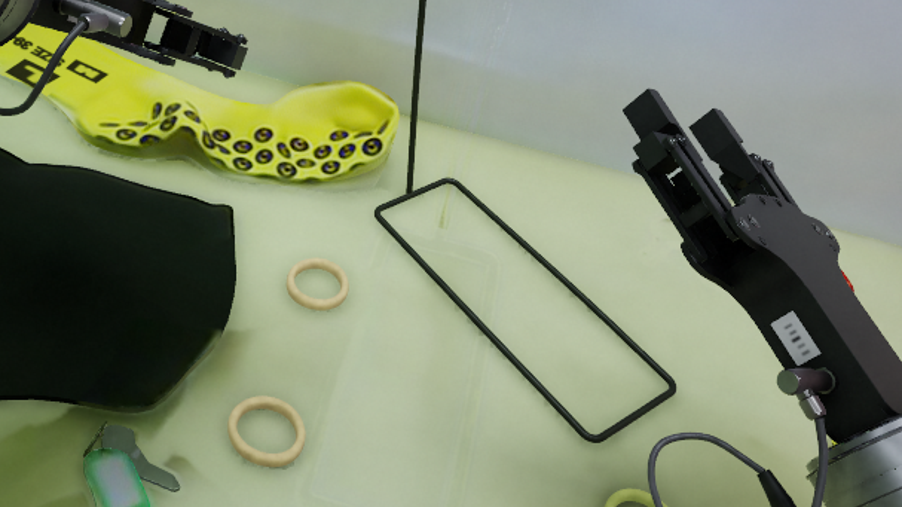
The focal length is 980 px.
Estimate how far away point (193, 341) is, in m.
0.527
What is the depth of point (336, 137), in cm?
67.9
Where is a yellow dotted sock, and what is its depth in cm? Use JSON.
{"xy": [248, 144], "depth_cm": 66.7}
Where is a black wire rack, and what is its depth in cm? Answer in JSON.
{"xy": [381, 208], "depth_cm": 63.7}
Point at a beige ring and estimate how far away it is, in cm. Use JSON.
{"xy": [237, 439], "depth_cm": 48.4}
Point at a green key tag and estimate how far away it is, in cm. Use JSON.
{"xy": [118, 492], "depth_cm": 45.7}
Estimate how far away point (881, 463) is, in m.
0.338
